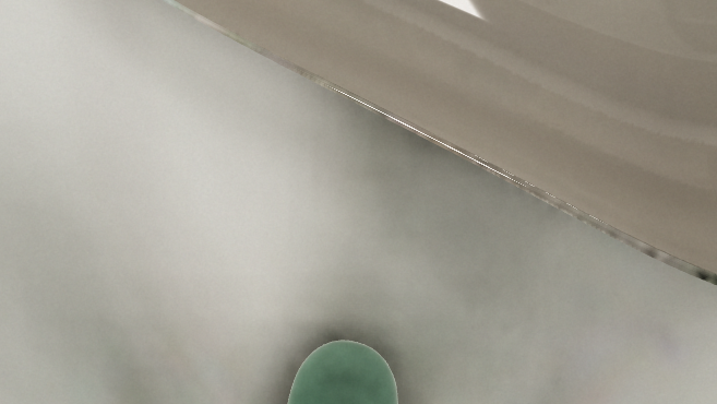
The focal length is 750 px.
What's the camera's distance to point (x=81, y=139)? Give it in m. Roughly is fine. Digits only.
0.13
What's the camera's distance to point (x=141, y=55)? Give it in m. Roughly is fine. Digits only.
0.12
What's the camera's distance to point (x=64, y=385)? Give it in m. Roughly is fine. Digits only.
0.16
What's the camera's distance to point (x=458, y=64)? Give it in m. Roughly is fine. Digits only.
0.11
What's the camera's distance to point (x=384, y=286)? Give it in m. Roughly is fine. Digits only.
0.14
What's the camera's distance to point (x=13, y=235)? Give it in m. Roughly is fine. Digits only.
0.14
